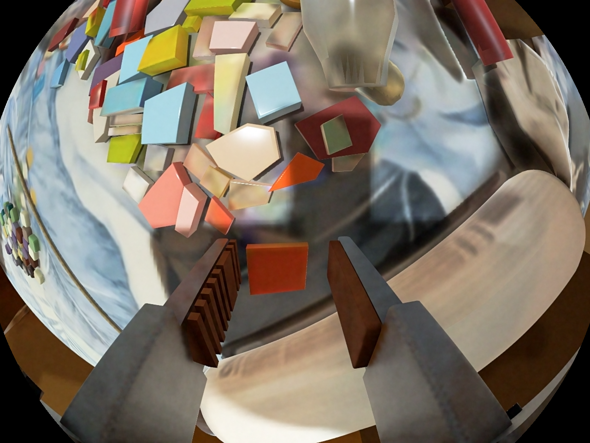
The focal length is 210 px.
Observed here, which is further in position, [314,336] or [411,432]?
[314,336]

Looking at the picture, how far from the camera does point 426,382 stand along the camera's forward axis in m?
0.02

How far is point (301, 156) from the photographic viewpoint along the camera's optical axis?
65 millimetres

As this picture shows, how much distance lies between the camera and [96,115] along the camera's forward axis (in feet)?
0.17

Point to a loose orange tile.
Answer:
(276,275)

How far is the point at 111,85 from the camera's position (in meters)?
0.05

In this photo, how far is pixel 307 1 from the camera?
36mm

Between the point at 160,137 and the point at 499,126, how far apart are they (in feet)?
0.45

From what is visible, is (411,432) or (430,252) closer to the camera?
(411,432)

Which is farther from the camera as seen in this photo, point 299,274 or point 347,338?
point 299,274

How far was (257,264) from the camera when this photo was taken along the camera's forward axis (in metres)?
0.08

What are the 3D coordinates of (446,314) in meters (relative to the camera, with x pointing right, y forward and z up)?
(0.043, 0.046, -0.026)

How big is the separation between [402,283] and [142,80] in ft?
0.36

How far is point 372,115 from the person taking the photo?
0.200 ft

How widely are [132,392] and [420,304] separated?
4.4cm

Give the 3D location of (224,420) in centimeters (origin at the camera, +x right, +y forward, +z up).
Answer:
(-2.8, 5.6, -7.9)

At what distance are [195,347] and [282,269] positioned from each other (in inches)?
1.85

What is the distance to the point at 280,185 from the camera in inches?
2.68
